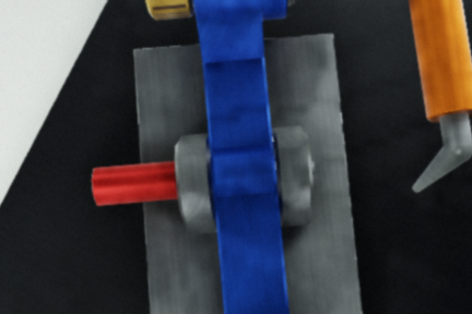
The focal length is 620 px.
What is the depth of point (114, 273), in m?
0.22
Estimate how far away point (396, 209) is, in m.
0.22
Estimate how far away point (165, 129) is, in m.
0.19
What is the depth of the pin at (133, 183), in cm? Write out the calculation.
Physical span ≈ 1.1 cm
Opposite edges: (132, 164), (135, 202)
Span in the image = √((135 - 132)² + (202 - 164)²) = 38 px
Depth = focal length × physical span / span in the image = 620 × 1.1 / 38 = 17.9 cm
